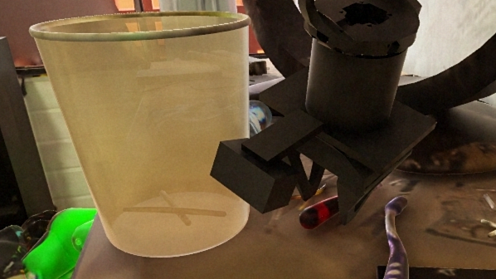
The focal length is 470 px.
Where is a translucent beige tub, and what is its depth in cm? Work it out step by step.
Location: (159, 119)
Opposite edges: (68, 134), (249, 134)
Size in pixels = 249 - 68 = 181 px
Physical size: about 12.2 cm
Distance from the camera = focal length * physical size / size in pixels = 470 * 12.2 / 181 = 31.7 cm
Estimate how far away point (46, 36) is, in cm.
27.7
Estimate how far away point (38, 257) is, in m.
1.532
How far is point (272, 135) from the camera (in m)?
0.267
